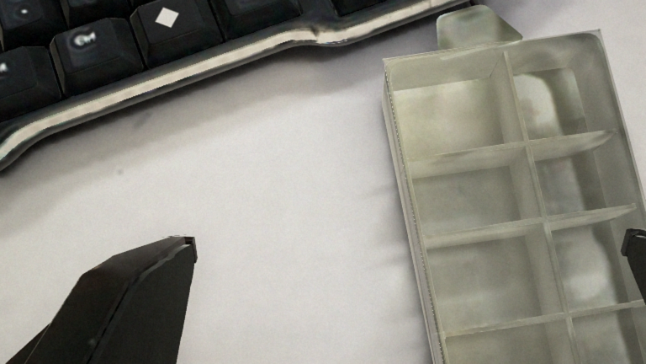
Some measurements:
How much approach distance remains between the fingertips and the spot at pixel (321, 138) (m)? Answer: Looks like 0.065 m.
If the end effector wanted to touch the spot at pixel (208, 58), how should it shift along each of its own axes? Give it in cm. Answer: You'd move 5.2 cm to the left, 1.9 cm up and 6.6 cm forward.
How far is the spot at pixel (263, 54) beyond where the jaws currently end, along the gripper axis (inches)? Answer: About 3.0 in, forward only.
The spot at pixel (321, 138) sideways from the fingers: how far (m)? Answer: It comes to 0.020 m to the left.
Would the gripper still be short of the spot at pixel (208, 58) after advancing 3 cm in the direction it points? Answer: yes
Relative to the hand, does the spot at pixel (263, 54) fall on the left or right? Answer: Left for the spot at pixel (263, 54).
